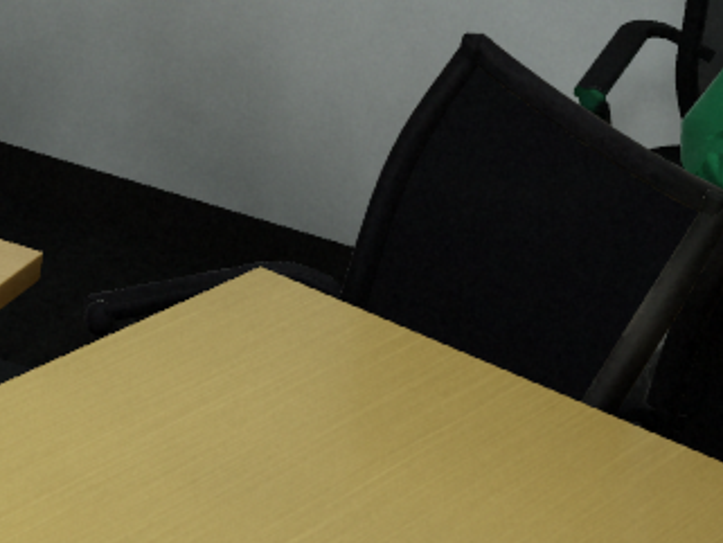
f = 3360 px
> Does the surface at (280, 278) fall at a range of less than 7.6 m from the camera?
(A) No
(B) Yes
B
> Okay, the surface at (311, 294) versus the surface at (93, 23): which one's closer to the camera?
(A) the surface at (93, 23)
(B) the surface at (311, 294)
B
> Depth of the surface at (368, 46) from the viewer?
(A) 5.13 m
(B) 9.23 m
A
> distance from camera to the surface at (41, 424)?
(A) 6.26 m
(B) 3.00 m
B
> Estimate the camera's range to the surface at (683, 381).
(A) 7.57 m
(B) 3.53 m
B
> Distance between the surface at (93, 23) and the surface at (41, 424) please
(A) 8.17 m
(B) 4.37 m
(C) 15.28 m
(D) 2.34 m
D
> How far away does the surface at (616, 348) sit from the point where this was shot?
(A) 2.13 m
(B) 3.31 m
B
